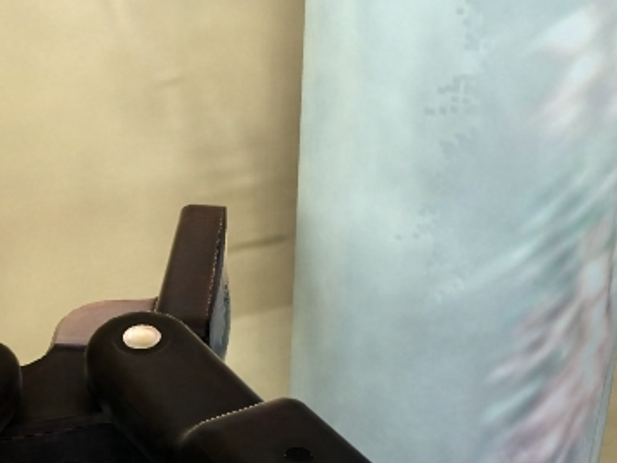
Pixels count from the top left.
To aim the arm at pixel (x=59, y=123), jog it 7.1 cm left and 0.9 cm up.
Measured against the claw, pixel (x=240, y=354) lies left.
According to the wrist camera, pixel (x=240, y=354) sits relative to the claw's center line at 4.1 cm down.
In the pointing direction, the distance still to close between the jaws and pixel (x=240, y=354) is 3.1 cm.
